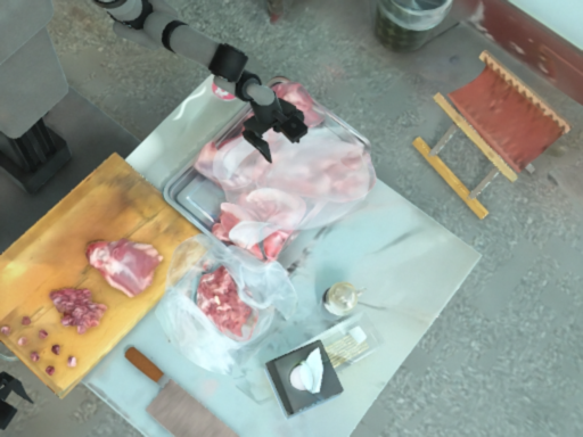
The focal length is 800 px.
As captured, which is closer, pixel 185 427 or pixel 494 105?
pixel 185 427

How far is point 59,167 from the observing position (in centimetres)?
213.8

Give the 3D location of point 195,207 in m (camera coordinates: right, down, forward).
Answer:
(-0.225, -0.025, 1.863)

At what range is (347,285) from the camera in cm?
169.2

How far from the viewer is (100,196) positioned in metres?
1.83

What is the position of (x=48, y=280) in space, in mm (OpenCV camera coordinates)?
(-533, 136, 1751)

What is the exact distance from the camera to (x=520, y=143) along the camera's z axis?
2172 mm

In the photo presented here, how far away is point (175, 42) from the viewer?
159.4 centimetres

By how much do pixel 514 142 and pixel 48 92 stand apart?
1231mm

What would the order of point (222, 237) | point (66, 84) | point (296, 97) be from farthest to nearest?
point (296, 97) → point (222, 237) → point (66, 84)

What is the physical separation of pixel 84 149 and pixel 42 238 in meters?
0.45

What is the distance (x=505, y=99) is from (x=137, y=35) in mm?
1078

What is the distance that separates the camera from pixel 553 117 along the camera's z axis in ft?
7.16

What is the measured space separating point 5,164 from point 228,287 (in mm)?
724

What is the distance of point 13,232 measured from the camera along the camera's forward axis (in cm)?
206.7

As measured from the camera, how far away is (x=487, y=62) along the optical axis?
88.25 inches

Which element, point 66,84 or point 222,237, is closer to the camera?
point 66,84
